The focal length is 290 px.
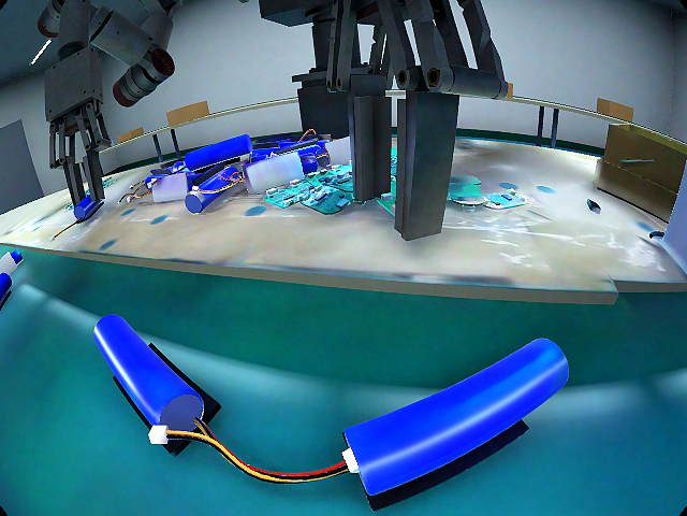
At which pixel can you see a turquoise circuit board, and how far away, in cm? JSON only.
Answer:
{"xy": [464, 199], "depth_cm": 17.9}

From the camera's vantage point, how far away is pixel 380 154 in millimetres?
160

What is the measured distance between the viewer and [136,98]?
443 millimetres

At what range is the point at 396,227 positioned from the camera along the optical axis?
13.7cm

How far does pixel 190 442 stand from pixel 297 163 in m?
0.23

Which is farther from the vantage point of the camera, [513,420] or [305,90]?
[305,90]

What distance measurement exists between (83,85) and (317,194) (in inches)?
13.91

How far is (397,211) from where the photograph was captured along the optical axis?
13.2 centimetres

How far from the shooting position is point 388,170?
0.17 metres

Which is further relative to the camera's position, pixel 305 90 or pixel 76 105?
pixel 305 90

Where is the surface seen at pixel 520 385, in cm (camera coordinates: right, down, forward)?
(4.7, 3.4, 6.3)

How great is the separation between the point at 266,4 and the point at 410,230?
0.62m

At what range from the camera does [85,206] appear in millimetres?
251

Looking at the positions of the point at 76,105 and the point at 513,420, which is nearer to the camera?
the point at 513,420

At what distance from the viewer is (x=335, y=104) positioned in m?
0.54

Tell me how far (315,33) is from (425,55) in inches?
23.17

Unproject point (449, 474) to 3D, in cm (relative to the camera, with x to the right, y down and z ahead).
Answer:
(2.9, 5.9, 6.0)

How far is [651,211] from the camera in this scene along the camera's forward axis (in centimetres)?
15.5
